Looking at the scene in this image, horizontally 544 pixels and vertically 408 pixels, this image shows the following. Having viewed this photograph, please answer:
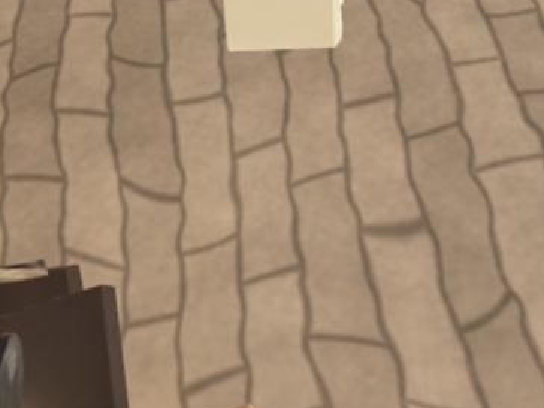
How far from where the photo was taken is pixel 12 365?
0.110 m

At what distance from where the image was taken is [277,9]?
7.59 inches

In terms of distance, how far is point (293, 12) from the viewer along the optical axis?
0.632ft

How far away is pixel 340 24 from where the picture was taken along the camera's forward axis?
194mm

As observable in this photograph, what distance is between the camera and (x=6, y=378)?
10.8cm

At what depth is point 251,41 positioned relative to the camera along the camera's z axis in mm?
196
